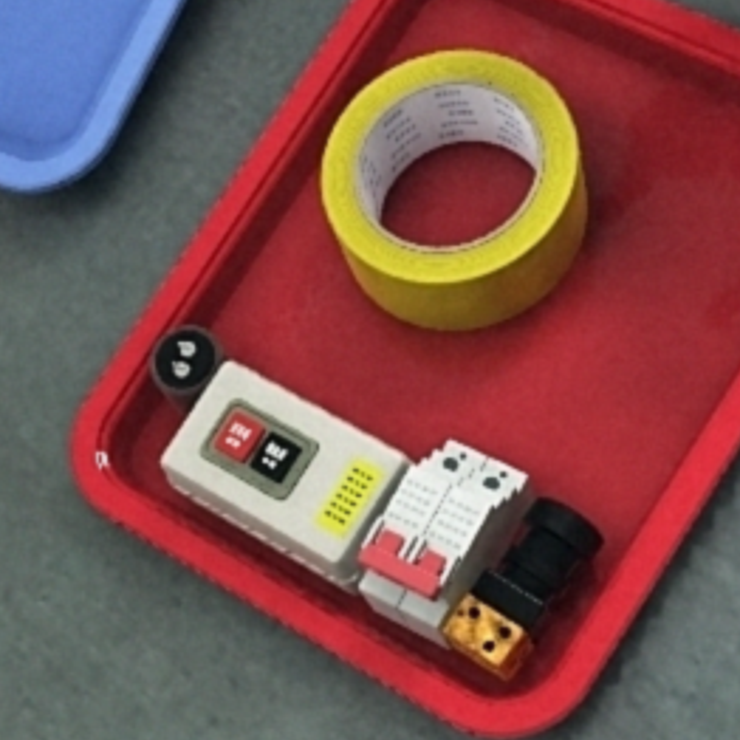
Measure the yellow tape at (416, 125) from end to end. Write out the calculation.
True span: about 11.9 cm
Edge pixels: (413, 59), (501, 321)
Apparent span = sqrt((501 - 413)^2 + (321 - 59)^2) = 276 px
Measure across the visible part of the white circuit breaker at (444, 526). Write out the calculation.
True span: about 7.9 cm
Edge pixels: (394, 620), (484, 454)
Apparent span = sqrt((484 - 394)^2 + (620 - 454)^2) = 189 px
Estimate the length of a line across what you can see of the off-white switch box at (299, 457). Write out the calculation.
True span: about 6.1 cm
Edge pixels: (254, 536), (326, 412)
Apparent span = sqrt((326 - 254)^2 + (536 - 412)^2) = 143 px
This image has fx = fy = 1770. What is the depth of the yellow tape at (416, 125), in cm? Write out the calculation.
Distance from the camera = focal length * true span / apparent span = 1770 * 11.9 / 276 = 76.3 cm
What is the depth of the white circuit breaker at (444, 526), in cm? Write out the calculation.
Distance from the camera = focal length * true span / apparent span = 1770 * 7.9 / 189 = 74.0 cm
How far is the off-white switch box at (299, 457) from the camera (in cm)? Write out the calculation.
Distance from the camera = focal length * true span / apparent span = 1770 * 6.1 / 143 = 75.5 cm
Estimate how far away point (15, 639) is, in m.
0.800
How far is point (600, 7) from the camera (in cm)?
78.8
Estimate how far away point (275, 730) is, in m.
0.758
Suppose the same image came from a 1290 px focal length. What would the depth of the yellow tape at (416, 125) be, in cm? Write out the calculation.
Distance from the camera = focal length * true span / apparent span = 1290 * 11.9 / 276 = 55.6 cm
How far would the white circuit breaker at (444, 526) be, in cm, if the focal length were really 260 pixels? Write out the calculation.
Distance from the camera = focal length * true span / apparent span = 260 * 7.9 / 189 = 10.9 cm
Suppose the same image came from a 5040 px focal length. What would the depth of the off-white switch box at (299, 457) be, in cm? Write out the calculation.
Distance from the camera = focal length * true span / apparent span = 5040 * 6.1 / 143 = 215.0 cm
